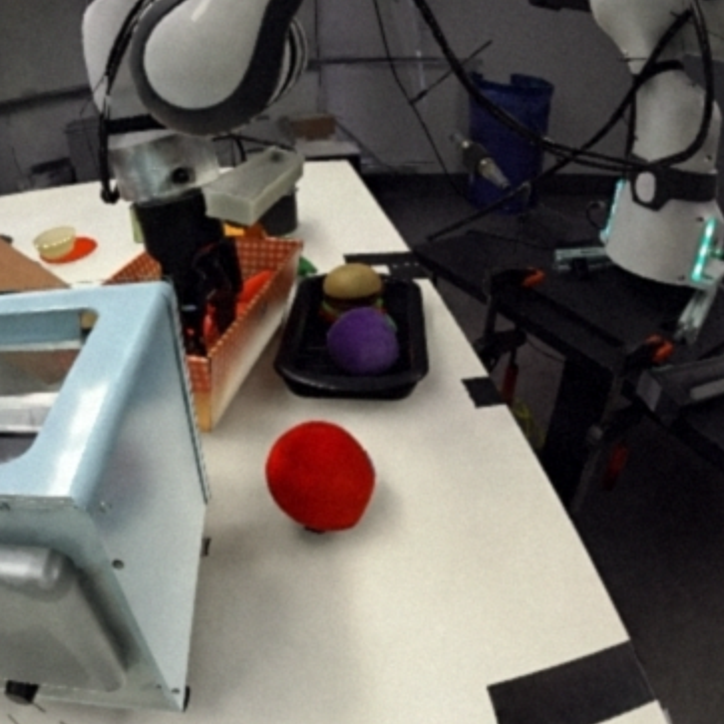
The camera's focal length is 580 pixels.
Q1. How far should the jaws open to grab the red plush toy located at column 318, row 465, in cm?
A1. 8.1

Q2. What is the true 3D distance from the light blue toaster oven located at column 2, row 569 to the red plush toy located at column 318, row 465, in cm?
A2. 23.6

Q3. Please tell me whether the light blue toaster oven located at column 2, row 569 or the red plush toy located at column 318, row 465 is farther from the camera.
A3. red plush toy

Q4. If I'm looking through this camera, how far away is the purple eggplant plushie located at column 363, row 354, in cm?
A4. 54.5

